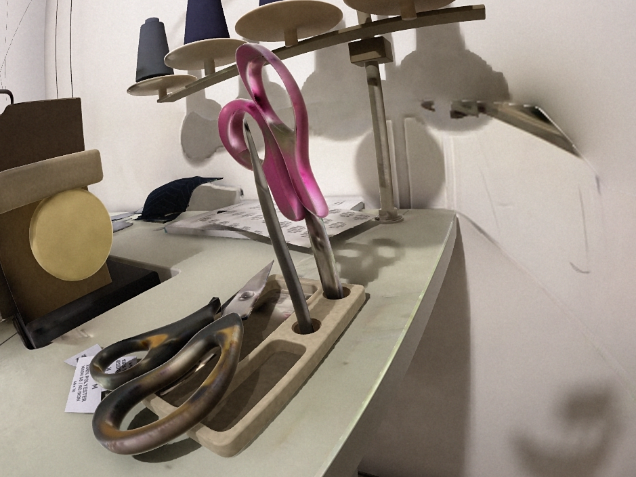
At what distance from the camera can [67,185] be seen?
0.219 metres

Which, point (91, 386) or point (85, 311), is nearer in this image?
point (91, 386)

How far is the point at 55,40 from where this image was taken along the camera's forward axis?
2.807 ft

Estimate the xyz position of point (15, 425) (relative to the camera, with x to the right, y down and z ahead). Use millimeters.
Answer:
(-169, 106, 102)

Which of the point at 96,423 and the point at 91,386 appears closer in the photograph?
the point at 96,423

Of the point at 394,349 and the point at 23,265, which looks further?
the point at 23,265

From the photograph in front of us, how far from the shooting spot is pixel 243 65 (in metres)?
0.168

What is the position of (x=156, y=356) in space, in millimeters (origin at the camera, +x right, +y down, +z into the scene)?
(-82, 60, 143)

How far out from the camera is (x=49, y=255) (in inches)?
8.20

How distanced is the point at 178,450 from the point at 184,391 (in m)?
0.038

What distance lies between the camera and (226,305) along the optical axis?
8.06 inches

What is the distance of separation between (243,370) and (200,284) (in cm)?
14.8

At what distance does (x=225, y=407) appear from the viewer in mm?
133

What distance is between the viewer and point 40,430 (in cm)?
10.4

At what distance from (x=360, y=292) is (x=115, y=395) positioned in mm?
158

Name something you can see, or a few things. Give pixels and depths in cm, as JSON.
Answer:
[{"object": "pink handled scissors", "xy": [285, 185], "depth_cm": 19.2}, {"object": "tweezers", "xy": [301, 306], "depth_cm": 17.3}]

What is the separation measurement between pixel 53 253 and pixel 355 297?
251 millimetres

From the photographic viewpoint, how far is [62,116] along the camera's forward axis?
238mm
